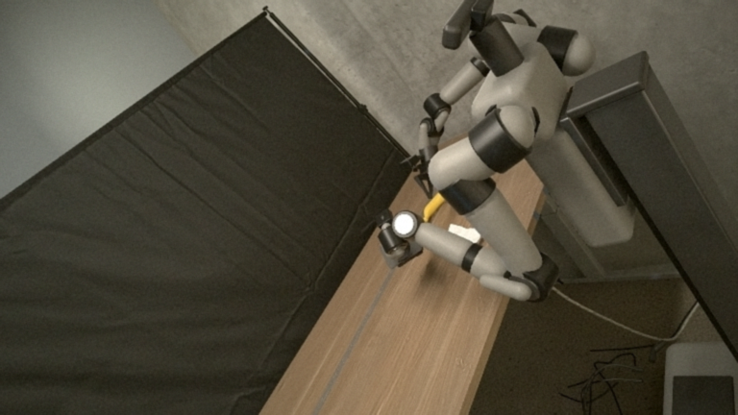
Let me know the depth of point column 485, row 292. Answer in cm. approximately 111 cm
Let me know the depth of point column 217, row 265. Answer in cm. approximately 144 cm
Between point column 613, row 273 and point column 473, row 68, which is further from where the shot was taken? point column 613, row 273
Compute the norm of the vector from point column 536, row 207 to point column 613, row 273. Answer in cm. approximately 109 cm
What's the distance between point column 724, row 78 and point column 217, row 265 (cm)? approximately 159 cm
